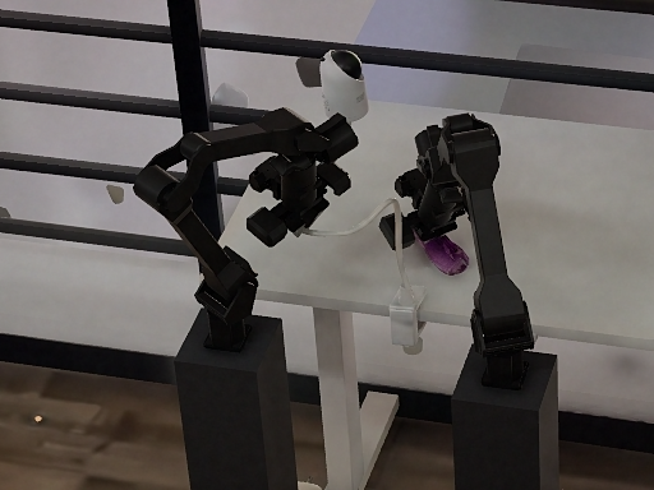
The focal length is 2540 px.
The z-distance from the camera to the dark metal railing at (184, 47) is 5.04 m.
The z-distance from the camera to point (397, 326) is 4.33 m.
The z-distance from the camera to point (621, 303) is 4.30 m.
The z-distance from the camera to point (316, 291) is 4.38 m.
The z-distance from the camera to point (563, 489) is 5.09 m.
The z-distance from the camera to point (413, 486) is 5.12 m.
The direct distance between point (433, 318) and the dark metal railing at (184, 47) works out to 1.00 m.
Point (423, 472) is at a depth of 5.15 m.
